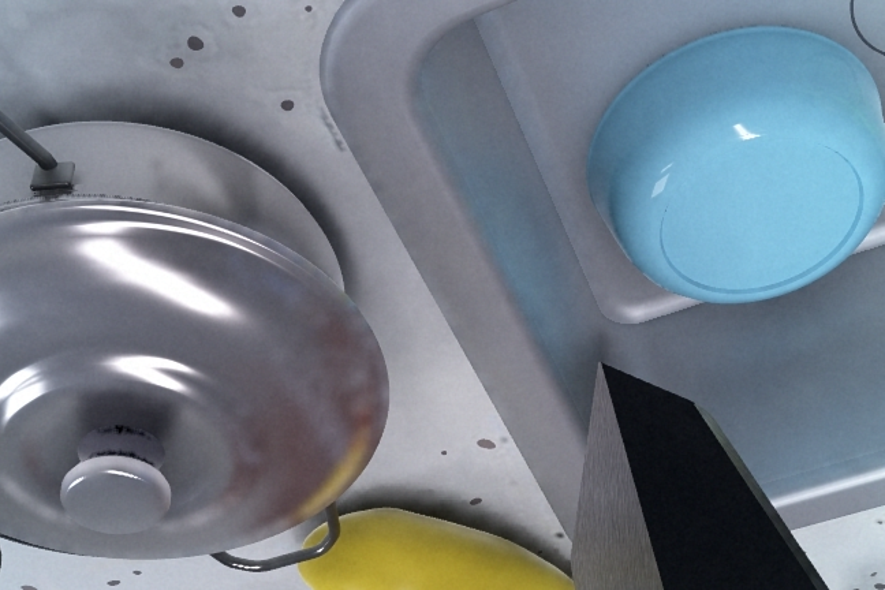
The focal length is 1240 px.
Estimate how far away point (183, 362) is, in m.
0.211
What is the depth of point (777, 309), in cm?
34.7
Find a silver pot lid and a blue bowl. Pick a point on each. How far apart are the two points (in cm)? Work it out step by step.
Silver pot lid: at (155, 318), depth ≈ 20.5 cm
Blue bowl: at (784, 112), depth ≈ 28.5 cm
Offset in the image plane ≈ 13.9 cm
Depth offset = 28.5 - 20.5 = 8.0 cm
Total distance = √(offset in the image plane² + depth offset²) = √(13.9² + 8.0²) = 16.0 cm
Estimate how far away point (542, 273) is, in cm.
29.5
